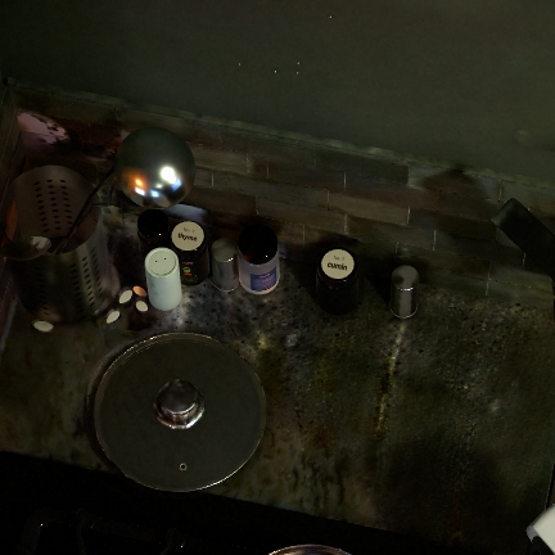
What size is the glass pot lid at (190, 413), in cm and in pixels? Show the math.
Physical size ≈ 19.3 cm
Opposite edges: (93, 413), (267, 413)
Size in the image = 267 - 93 = 174 px
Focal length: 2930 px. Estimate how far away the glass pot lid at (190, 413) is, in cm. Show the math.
Distance = focal length · physical size / size in the image = 2930 · 19.3 / 174 = 325.0 cm
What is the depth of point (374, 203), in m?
3.179
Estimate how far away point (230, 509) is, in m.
3.221
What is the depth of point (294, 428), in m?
3.264
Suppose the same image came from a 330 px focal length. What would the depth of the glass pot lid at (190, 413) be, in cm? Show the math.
Distance = focal length · physical size / size in the image = 330 · 19.3 / 174 = 36.6 cm
